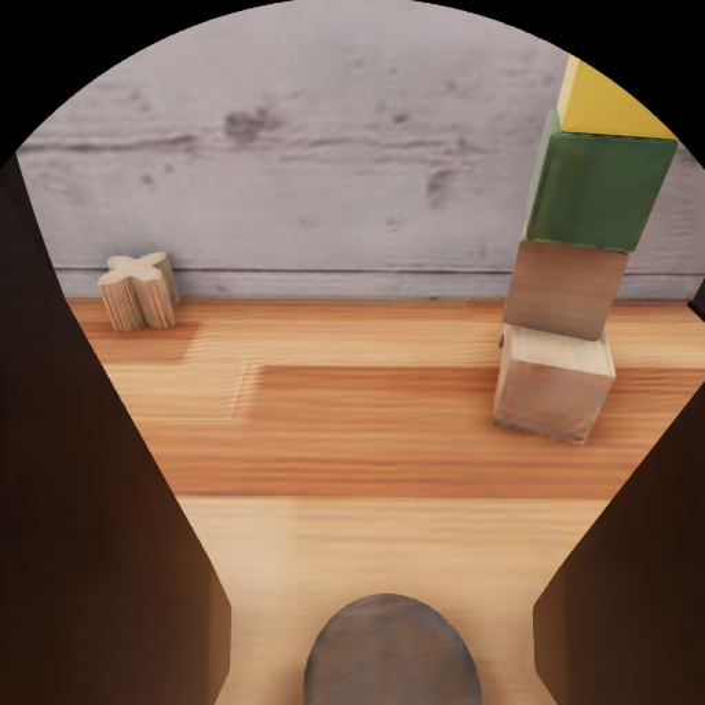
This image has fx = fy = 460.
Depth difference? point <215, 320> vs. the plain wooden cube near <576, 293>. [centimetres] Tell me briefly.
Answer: About 6.9 cm further away.
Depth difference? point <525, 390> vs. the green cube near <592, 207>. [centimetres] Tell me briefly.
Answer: About 2.3 cm further away.
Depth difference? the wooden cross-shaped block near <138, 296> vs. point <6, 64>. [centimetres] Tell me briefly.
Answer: About 17.9 cm further away.
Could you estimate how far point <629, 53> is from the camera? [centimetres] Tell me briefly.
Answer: Close to 1.4 cm.
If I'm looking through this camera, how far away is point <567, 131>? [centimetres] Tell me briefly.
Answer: About 11.3 cm.
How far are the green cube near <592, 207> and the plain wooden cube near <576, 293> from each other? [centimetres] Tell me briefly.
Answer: About 2.6 cm, straight-line.
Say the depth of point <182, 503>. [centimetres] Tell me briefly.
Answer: Maybe 13.3 cm.
